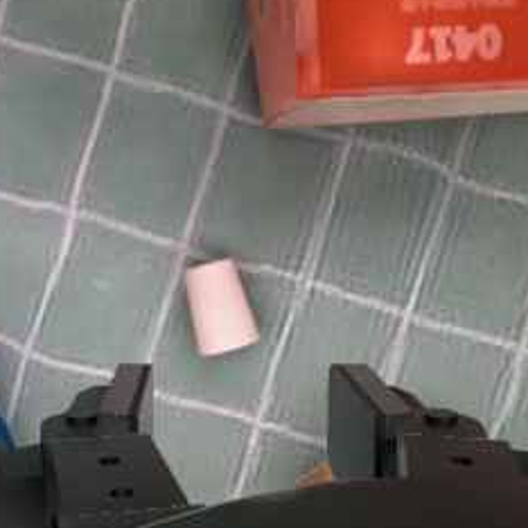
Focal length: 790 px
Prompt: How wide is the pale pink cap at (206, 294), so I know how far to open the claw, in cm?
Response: 1.7cm.

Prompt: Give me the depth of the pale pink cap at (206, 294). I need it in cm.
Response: 24.1cm.

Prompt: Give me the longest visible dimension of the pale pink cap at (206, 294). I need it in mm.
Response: 26mm.

